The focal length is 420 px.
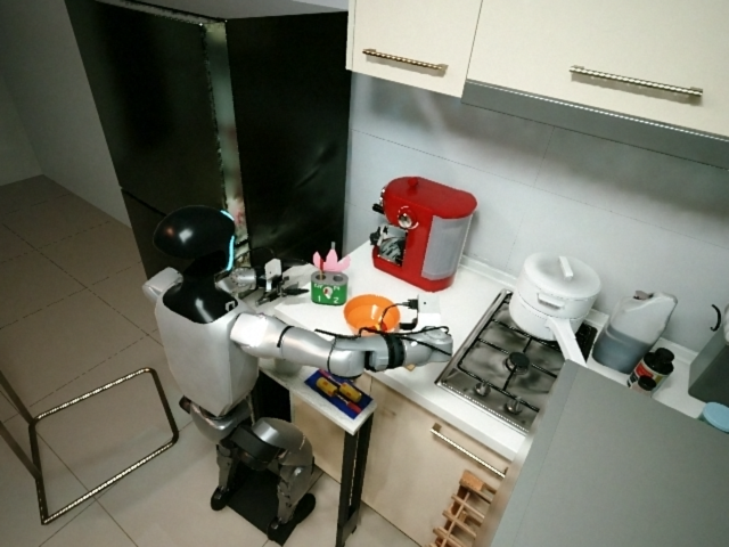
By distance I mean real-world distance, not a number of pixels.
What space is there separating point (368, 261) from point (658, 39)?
0.94 m

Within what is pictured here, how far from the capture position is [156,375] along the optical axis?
77.83 inches

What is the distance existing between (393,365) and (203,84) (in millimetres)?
720

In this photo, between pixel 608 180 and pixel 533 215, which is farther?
pixel 533 215

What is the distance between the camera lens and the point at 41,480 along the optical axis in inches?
61.78

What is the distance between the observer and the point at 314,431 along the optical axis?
4.853ft

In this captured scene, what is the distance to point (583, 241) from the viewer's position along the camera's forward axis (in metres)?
1.20

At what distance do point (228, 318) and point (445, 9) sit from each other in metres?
0.76

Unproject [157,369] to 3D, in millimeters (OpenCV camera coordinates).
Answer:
(-994, 463, 2028)

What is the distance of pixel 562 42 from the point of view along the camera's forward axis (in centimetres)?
76.4

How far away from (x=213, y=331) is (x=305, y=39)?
77.3cm

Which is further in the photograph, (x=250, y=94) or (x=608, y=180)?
(x=608, y=180)

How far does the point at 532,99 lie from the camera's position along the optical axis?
2.705ft

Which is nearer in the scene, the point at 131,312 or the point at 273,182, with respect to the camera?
the point at 273,182

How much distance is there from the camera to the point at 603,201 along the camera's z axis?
1118mm

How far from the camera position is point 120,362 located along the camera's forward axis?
2.04m

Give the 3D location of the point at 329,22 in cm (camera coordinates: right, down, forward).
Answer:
(-9.3, -67.0, 112.6)
